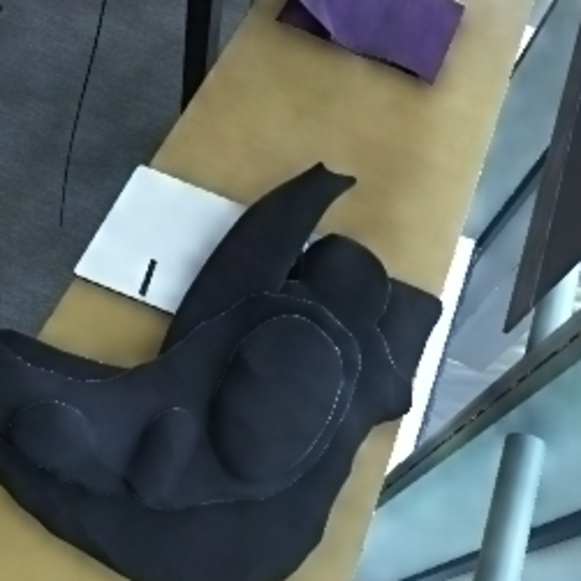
the spot at pixel (315, 52) observed depth = 118.1 centimeters
distance camera to the spot at pixel (153, 348) = 84.4 centimeters
more remote of the purple folder near (390, 21) and the dark jacket near (202, 482) = the purple folder
lens-to-spot at pixel (459, 454) distance = 76.9 centimeters
depth reading for the spot at pixel (503, 438) = 70.4 centimeters
camera range gap the spot at pixel (209, 174) over the spot at pixel (24, 466) = 30.4 centimeters
the spot at pixel (563, 459) depth from viewpoint = 69.4 centimeters
d(the dark jacket near (202, 482), the purple folder near (390, 21)) = 91.9 centimeters
